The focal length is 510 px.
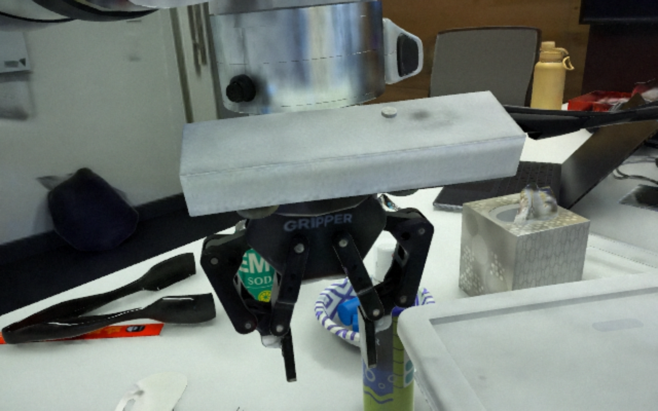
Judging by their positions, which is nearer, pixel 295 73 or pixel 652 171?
pixel 295 73

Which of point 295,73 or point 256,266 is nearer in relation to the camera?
point 295,73

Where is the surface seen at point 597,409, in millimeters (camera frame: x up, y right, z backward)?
(-127, 167, -319)

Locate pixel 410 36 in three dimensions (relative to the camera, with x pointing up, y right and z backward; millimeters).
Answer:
(100, 48, -302)

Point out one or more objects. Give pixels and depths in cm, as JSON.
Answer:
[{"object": "orange packet", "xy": [124, 331], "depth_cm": 66.4}, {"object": "yellow water bottle", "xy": [548, 96], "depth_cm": 154.4}]

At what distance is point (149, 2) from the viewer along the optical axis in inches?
6.97

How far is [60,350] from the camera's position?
2.095ft

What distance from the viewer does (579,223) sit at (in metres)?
0.613

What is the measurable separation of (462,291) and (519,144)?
1.841 ft

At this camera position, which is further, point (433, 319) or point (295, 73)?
point (433, 319)

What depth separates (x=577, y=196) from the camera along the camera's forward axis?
0.912 m

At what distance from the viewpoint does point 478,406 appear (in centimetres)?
31.8

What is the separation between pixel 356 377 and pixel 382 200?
1.583ft

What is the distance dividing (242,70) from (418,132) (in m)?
0.093

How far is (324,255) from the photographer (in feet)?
0.994

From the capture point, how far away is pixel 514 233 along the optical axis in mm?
595

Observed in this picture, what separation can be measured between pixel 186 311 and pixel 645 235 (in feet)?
2.479

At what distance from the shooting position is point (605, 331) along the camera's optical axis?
39.2cm
